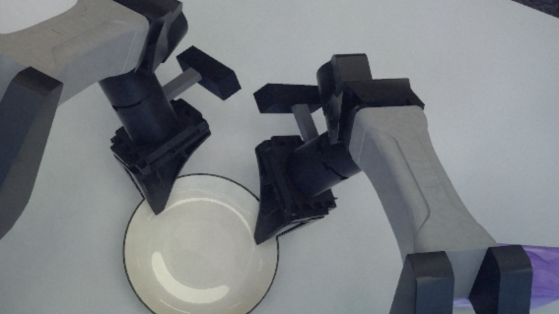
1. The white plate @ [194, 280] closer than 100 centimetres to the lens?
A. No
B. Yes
B
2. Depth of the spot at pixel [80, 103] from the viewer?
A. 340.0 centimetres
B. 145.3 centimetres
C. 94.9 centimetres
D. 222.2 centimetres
C
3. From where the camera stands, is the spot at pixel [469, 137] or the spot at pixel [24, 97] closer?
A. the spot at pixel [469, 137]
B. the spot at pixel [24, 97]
B
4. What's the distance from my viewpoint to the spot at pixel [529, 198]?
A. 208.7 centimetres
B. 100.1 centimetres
B
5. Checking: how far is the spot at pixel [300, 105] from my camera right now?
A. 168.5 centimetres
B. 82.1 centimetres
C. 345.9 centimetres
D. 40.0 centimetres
B
